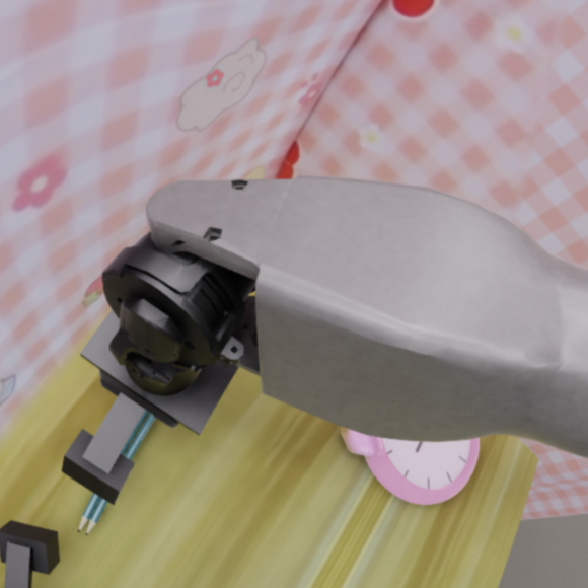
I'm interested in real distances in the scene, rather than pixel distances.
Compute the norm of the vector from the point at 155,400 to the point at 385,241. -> 20.4 centimeters
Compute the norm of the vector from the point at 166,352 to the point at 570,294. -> 17.8 centimeters
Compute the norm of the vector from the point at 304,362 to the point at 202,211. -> 7.3 centimeters
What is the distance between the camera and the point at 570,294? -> 16.8 centimeters
